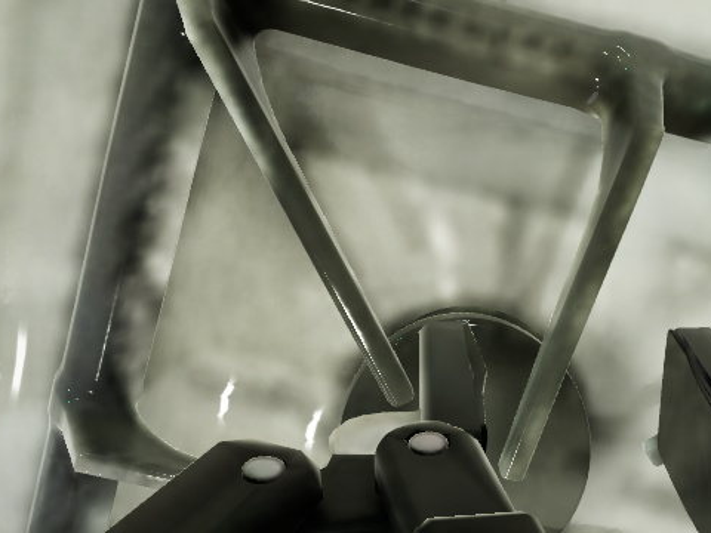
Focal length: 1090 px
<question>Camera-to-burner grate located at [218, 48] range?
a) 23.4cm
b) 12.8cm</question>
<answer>a</answer>
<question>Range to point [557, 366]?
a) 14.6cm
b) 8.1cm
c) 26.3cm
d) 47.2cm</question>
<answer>c</answer>
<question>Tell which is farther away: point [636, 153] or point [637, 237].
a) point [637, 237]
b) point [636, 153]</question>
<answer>a</answer>
